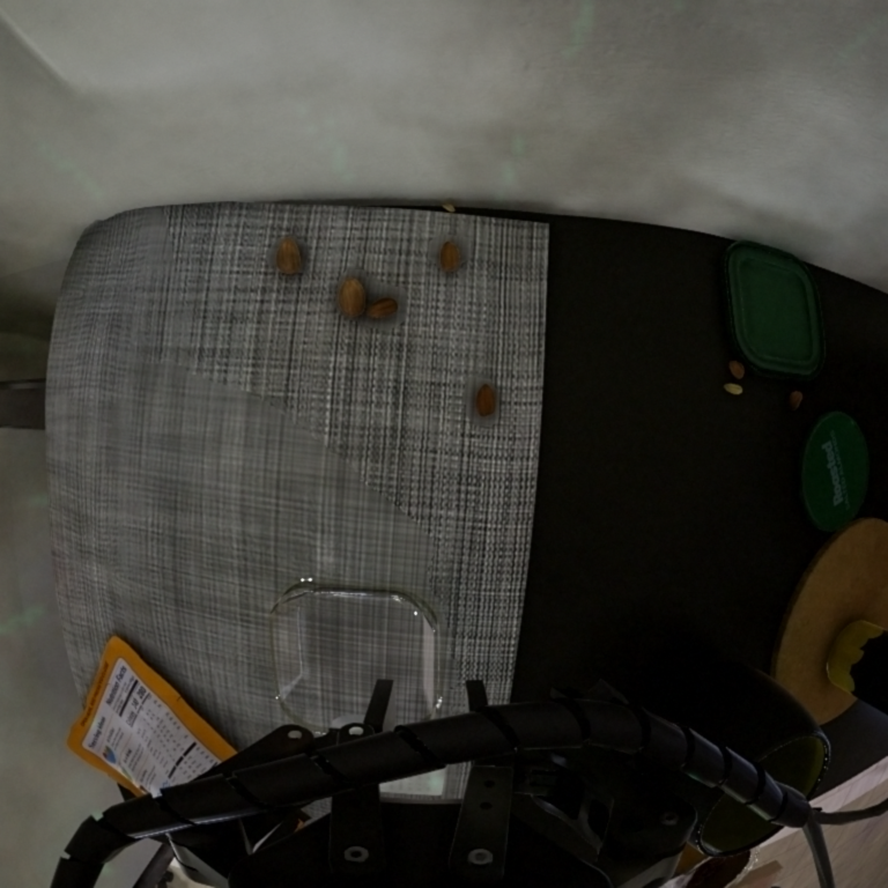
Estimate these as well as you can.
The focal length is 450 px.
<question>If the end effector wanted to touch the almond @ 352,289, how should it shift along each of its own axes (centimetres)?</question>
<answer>4.4 cm to the left, 18.8 cm up, 5.9 cm forward</answer>
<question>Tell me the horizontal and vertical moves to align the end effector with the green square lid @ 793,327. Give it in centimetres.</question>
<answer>25.1 cm to the right, 18.8 cm up</answer>
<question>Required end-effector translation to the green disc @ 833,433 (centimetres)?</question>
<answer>28.6 cm to the right, 11.4 cm up, 7.4 cm forward</answer>
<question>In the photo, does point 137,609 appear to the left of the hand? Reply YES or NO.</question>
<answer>YES</answer>
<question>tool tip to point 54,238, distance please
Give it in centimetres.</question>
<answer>39.7 cm</answer>
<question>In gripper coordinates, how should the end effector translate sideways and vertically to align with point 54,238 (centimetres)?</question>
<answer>29.2 cm to the left, 26.3 cm up</answer>
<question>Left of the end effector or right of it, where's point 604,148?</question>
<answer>Right</answer>
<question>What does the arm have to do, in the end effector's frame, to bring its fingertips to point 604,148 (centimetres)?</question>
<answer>8.4 cm to the right, 25.0 cm up, 0.9 cm forward</answer>
